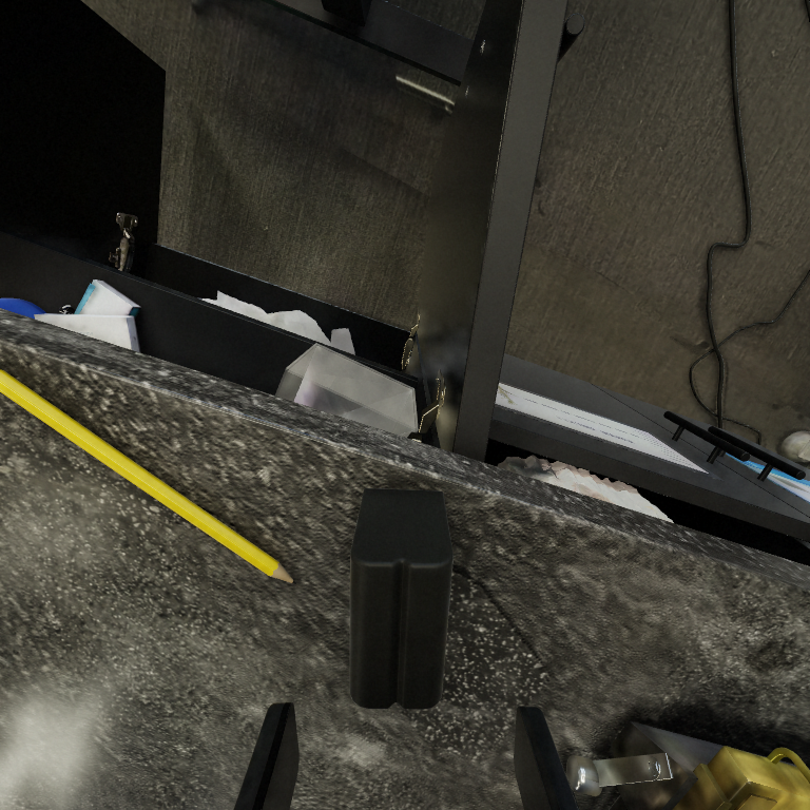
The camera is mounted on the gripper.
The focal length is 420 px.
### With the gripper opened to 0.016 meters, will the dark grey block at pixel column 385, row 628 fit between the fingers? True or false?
False

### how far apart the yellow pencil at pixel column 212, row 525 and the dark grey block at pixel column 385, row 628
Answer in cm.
I'd say 10.1 centimeters.

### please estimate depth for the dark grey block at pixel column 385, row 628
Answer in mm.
About 156 millimeters.

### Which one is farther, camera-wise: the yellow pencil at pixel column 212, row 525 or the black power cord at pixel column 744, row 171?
The farther one is the black power cord.

